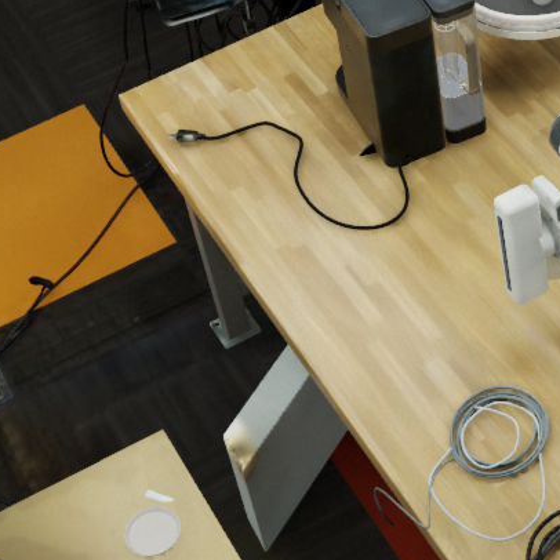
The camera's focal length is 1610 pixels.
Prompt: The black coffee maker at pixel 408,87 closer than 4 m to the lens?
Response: Yes.

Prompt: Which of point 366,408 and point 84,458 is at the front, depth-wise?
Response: Point 366,408 is closer.

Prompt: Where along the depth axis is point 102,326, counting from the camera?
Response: Depth: 3.76 m.

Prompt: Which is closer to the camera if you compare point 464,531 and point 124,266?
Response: The nearer one is point 464,531.

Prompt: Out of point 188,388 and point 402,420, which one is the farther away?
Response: Point 188,388.

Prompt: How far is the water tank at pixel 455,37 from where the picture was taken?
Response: The depth is 2.74 m.

